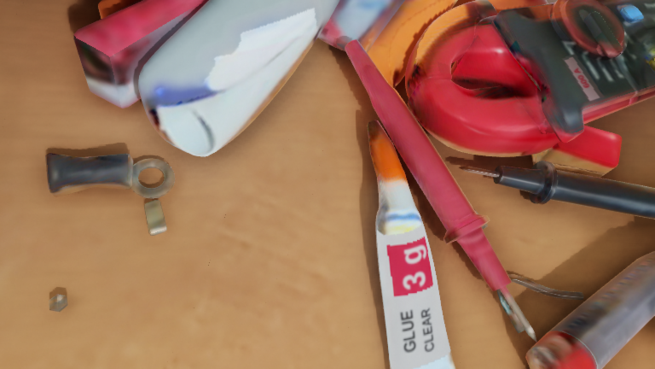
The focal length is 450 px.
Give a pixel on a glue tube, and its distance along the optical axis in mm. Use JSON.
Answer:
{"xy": [420, 325], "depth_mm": 123}

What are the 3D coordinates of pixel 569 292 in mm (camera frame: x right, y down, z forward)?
(77, 34, 142)

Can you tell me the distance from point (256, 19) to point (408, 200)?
6.9cm

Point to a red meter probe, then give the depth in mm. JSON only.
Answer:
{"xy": [397, 114], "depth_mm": 145}

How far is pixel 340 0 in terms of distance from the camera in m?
0.17

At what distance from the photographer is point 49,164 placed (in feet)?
0.40

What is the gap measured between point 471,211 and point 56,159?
12.0cm

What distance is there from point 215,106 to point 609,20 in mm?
144

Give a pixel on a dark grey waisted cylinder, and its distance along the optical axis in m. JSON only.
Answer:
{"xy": [66, 173], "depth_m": 0.120}

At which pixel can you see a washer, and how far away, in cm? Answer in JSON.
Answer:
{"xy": [155, 163], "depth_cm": 12.9}

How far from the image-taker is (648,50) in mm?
165

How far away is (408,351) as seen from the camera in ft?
0.40

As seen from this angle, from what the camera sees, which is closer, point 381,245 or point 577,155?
point 381,245

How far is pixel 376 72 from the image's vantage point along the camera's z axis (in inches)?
5.97

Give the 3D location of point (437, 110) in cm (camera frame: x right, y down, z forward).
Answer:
(3.5, -2.4, 14.3)

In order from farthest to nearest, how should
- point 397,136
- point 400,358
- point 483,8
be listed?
point 483,8 > point 397,136 > point 400,358

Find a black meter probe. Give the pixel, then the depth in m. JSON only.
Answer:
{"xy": [582, 193], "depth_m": 0.152}

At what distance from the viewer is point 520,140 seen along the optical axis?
146 mm

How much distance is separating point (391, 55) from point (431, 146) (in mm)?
40

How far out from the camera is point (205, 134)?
4.89 inches

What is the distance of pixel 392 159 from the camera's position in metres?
0.14

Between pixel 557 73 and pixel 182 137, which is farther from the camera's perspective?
pixel 557 73
